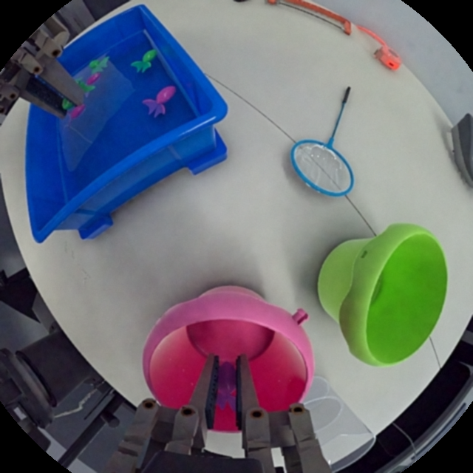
- What left-right and up-down translation of the end effector aligns it with the pink toy fish at x=162, y=98, leaving depth alone? Reply in plain English.
- The lateral and vertical move bringing the gripper in line with the pink toy fish at x=162, y=98 is 69 mm to the left and 234 mm up.
- What does the arm have to do, in the gripper's frame, to bring its fingertips to the green bucket at x=379, y=290? Reply in plain English.
- The arm brings its fingertips to the green bucket at x=379, y=290 by translating the gripper 181 mm to the right, 28 mm up and 72 mm forward.
- Work out how far the gripper fingertips are from the blue fish net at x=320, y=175. Reply in plain English.
- The blue fish net lies roughly 196 mm from the fingertips.
- How much farther forward along the tool axis is the pink toy fish at x=162, y=98 than the fingertips? Reply in plain English.
- Along the gripper's pointing direction, the pink toy fish at x=162, y=98 lies ahead of the fingertips by 36 mm.
